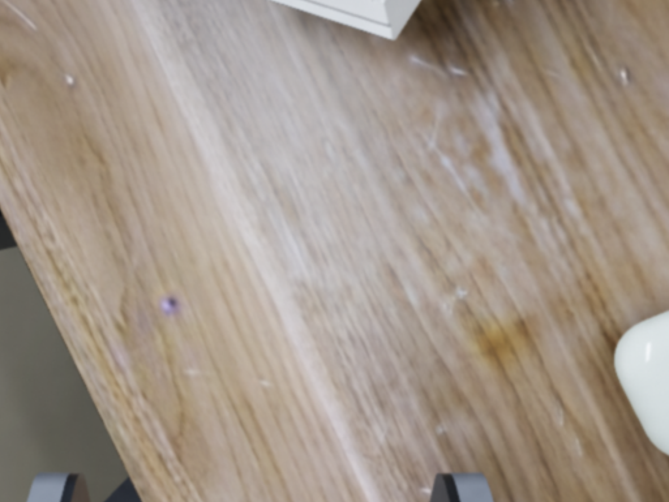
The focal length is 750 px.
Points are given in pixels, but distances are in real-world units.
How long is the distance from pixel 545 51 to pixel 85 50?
0.673 feet

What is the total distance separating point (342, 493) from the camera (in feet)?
1.164

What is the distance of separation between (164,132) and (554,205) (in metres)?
0.176

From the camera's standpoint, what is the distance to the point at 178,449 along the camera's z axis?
1.194ft

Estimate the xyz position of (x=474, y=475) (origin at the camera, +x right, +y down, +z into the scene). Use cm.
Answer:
(2.2, 3.5, 12.0)

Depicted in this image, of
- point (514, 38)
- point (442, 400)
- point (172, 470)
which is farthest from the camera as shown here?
point (172, 470)

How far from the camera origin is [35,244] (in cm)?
36.1

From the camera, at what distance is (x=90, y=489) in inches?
52.85

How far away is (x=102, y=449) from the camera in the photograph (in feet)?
4.359

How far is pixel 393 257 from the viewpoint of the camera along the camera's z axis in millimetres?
338

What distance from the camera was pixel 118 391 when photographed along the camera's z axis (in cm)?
36.5

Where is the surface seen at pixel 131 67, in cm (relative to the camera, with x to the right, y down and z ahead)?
(-9.5, -8.6, 34.3)

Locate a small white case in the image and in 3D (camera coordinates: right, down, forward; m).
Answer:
(665,351), at (0.127, 0.039, 0.305)

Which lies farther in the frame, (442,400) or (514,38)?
(442,400)

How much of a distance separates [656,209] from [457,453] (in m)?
0.134

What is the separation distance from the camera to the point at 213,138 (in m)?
0.342

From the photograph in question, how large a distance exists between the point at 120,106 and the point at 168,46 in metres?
0.036
